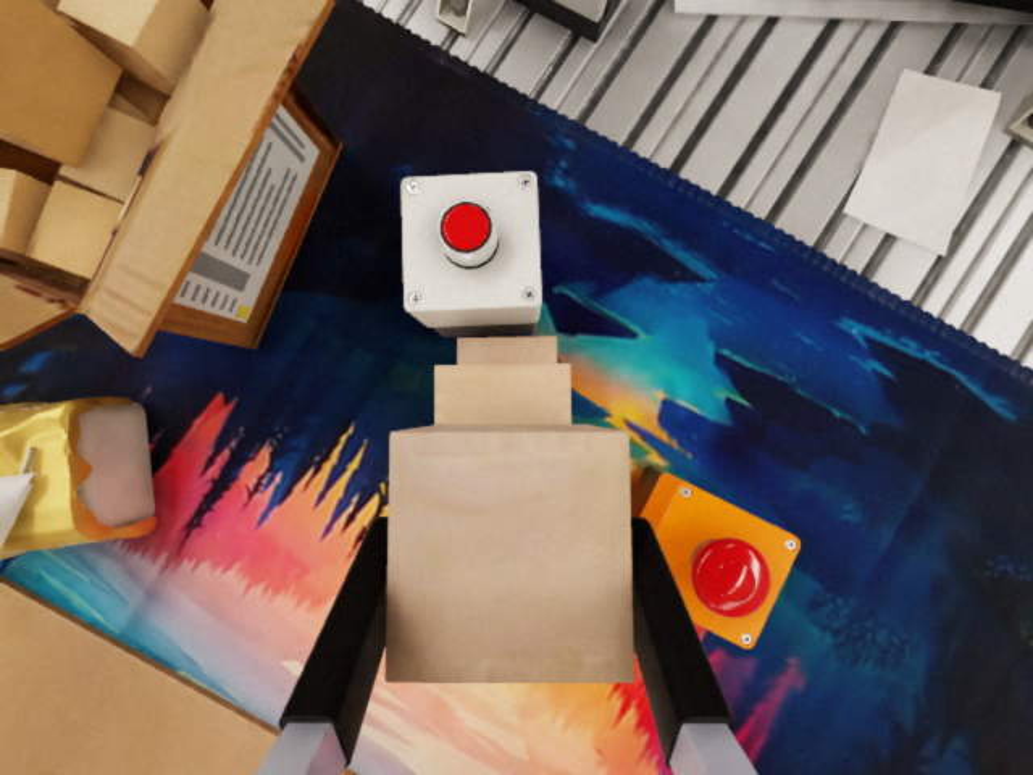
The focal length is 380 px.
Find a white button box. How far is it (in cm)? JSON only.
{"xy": [497, 257], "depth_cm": 20.0}
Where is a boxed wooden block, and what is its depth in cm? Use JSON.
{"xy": [86, 233], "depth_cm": 17.9}
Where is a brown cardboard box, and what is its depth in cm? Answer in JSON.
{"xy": [188, 278], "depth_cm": 21.4}
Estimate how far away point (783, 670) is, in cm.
26.8
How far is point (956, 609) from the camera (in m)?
0.267
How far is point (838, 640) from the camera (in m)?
0.268
